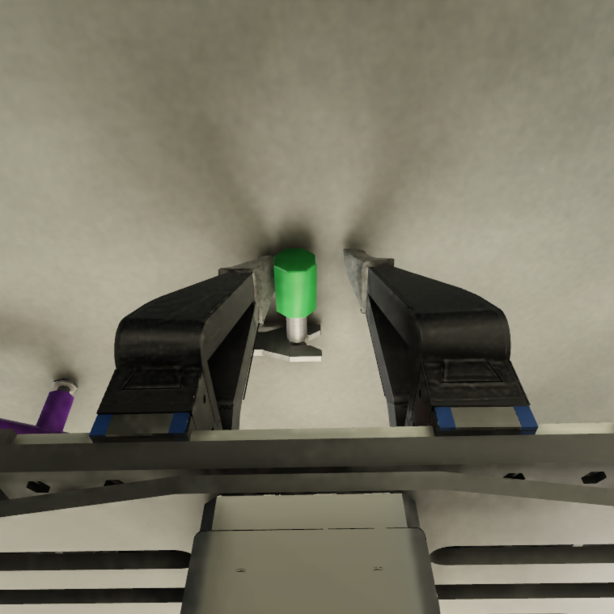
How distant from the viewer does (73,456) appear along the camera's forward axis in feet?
0.288

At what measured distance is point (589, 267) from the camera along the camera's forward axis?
18.8cm

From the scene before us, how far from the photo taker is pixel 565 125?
147 mm

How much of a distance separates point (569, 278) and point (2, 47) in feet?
0.680

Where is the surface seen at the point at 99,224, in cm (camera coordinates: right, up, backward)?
(-7.0, 2.8, -15.6)

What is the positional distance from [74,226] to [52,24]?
6.0cm

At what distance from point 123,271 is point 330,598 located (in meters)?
0.144

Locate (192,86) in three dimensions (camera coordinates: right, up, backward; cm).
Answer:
(-3.2, 6.2, -13.0)

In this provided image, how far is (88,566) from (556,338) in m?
0.207

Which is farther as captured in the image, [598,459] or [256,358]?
[256,358]

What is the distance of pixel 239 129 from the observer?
139 mm

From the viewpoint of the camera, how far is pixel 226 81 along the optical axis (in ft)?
0.427

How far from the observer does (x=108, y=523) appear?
6.7cm

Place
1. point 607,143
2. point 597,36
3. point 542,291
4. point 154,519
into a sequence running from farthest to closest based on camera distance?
1. point 542,291
2. point 607,143
3. point 597,36
4. point 154,519

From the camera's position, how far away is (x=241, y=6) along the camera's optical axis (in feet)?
0.390

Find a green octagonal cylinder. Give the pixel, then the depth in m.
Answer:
[288, 281], 0.160 m

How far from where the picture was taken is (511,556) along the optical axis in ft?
0.253

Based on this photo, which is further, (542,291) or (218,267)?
(542,291)
